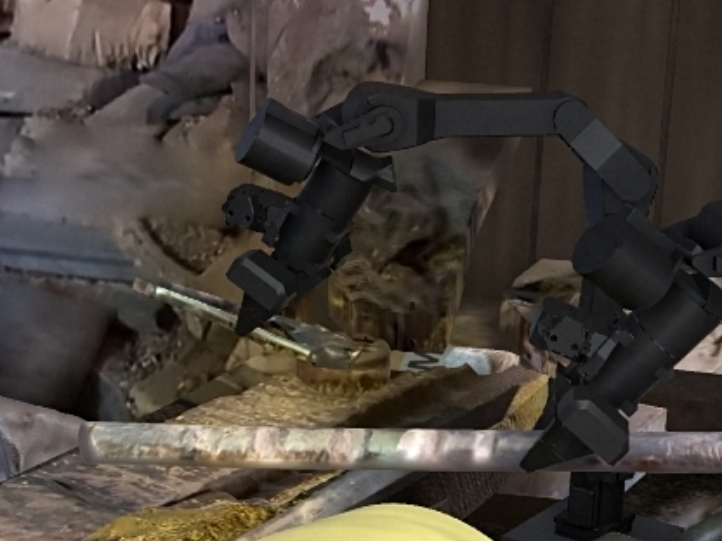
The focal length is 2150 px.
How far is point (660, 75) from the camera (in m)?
3.41
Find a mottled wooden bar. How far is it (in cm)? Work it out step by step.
Position in the image: (439, 453)
Edges: (78, 443), (527, 452)
Span in pixels = √((527 − 78)² + (452 − 443)²) = 449 px
Actual span ≈ 38.2 cm
Distance from the camera = focal length × actual span / span in pixels = 2150 × 38.2 / 449 = 182.9 cm
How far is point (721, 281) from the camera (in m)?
3.23
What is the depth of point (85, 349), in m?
3.09
